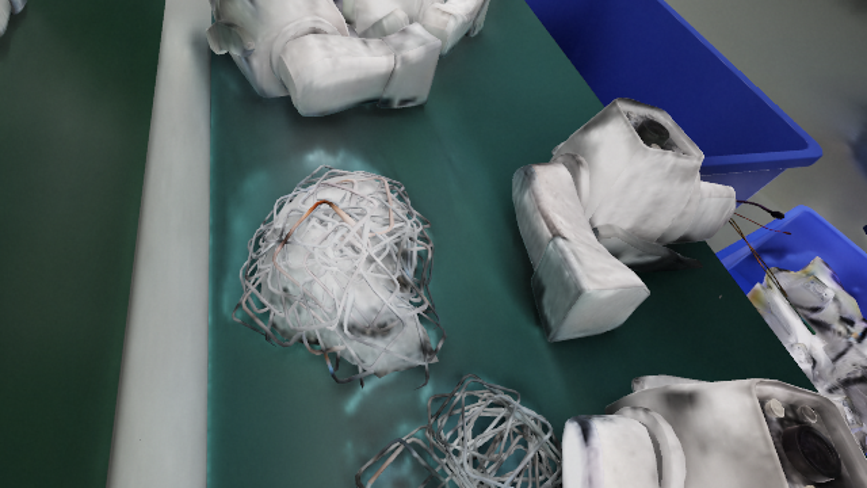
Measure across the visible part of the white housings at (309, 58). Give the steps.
Actual size ≈ 18.8 cm
Edge pixels: (233, 58), (438, 58)
Size in the image = 438 − 233 = 205 px
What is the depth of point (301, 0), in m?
0.371
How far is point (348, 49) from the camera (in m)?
0.379
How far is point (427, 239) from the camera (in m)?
0.345
